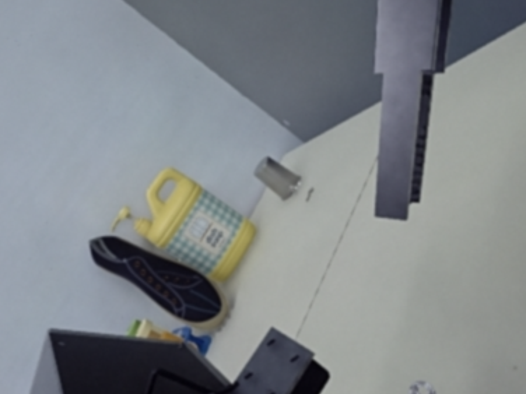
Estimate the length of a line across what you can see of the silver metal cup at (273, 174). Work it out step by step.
Physical span: about 9.1 cm
Endpoints: (258, 162), (294, 191)
Apparent span = sqrt((294 - 258)^2 + (191 - 162)^2) = 46 px
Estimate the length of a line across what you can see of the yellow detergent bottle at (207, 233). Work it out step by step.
Physical span: about 22.3 cm
Endpoints: (146, 195), (243, 256)
Apparent span = sqrt((243 - 146)^2 + (256 - 195)^2) = 115 px
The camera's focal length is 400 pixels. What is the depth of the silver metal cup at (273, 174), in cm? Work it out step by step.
Distance = focal length * physical span / apparent span = 400 * 9.1 / 46 = 79.1 cm
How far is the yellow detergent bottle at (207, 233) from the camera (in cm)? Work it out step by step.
Distance = focal length * physical span / apparent span = 400 * 22.3 / 115 = 77.6 cm
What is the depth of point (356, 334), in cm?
41.0
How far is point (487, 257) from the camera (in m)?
0.331
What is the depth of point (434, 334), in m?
0.332
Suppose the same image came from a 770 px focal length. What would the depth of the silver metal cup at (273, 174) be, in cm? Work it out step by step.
Distance = focal length * physical span / apparent span = 770 * 9.1 / 46 = 152.3 cm
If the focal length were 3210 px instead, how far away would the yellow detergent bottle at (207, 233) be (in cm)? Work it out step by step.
Distance = focal length * physical span / apparent span = 3210 * 22.3 / 115 = 622.5 cm
